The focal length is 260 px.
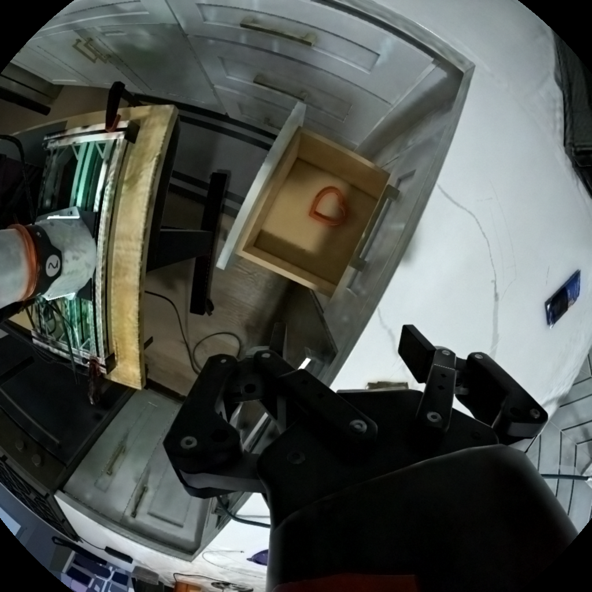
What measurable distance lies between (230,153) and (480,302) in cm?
112.3

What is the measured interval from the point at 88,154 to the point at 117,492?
3.401ft

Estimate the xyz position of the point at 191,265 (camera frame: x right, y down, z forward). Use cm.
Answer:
(-49.1, -14.3, 112.7)

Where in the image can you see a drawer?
[340, 36]

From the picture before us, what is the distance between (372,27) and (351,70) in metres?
0.137

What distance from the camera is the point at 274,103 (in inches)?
24.39

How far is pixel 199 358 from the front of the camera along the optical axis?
4.080 feet

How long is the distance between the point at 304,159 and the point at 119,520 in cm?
129.9

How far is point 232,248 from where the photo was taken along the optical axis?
1.541 feet

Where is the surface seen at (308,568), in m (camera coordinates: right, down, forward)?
(0.002, 0.045, 0.024)

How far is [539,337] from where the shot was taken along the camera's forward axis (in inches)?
11.07

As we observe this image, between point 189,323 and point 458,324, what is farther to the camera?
point 189,323

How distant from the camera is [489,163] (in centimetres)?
21.6

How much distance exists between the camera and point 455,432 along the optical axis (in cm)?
6.5

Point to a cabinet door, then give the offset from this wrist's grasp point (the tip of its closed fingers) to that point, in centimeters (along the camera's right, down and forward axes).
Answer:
(120, 448), offset (-75.7, 60.6, 57.8)

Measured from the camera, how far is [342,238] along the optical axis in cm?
70.5

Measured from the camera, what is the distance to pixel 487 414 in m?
0.088

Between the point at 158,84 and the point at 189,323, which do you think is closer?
the point at 158,84
